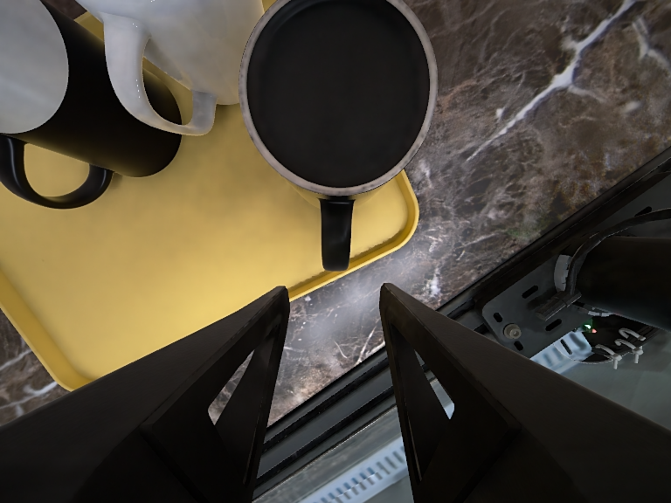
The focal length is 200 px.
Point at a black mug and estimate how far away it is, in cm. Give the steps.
Location: (359, 94)
Endpoints: (249, 135), (426, 135)
Size in pixels = 426 - 249 = 177 px
Real size: about 7.2 cm
Depth = focal length * real size / size in pixels = 200 * 7.2 / 177 = 8.1 cm
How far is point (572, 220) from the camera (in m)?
0.187
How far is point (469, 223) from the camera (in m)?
0.187
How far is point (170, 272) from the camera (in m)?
0.191
